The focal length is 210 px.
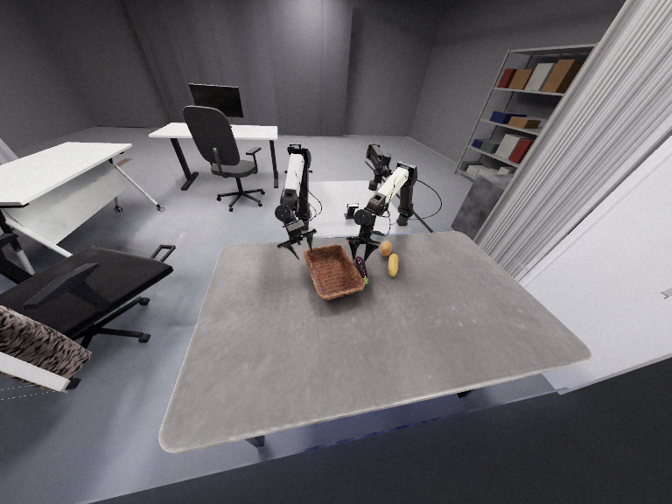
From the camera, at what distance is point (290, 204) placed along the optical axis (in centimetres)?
84.7

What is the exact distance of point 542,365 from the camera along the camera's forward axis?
689mm

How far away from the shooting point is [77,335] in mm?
1272

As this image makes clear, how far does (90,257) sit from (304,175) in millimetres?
1503

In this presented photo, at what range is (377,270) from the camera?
3.187 feet

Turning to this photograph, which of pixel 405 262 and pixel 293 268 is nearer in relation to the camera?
pixel 293 268

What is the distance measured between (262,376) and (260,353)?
0.07 metres

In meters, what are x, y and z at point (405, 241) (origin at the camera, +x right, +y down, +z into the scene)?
(0.395, -0.062, 1.166)

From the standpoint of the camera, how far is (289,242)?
830mm

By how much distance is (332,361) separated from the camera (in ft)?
2.14

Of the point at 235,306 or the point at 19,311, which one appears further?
the point at 19,311

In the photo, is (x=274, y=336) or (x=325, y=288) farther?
(x=325, y=288)

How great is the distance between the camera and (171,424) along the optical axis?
0.51m

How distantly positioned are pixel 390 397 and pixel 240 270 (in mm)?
745

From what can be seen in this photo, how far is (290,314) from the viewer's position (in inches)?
30.18

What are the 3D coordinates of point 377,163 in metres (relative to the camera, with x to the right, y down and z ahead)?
(0.302, -0.646, 1.493)

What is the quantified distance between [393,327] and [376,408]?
261 millimetres
